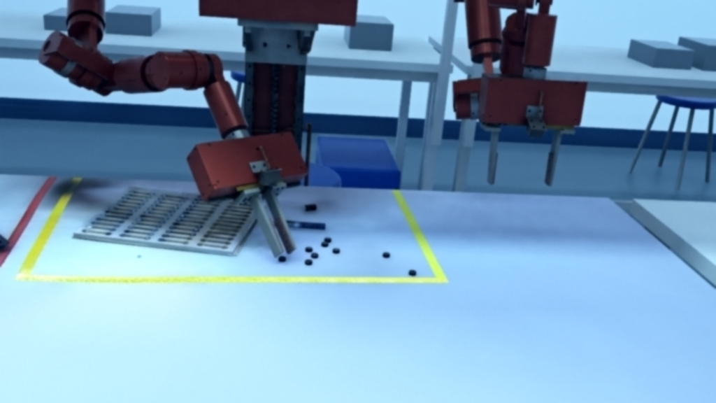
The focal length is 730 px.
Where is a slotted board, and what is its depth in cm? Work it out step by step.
Location: (130, 222)
Endpoints: (98, 212), (253, 229)
Size in pixels = √((253 − 98)² + (229 − 212)²) = 156 px
Actual size ≈ 24.6 cm
Distance = focal length × actual size / size in pixels = 730 × 24.6 / 156 = 115.1 cm
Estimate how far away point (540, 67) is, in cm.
116.9
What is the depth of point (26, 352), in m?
0.798
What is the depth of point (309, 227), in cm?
117.0
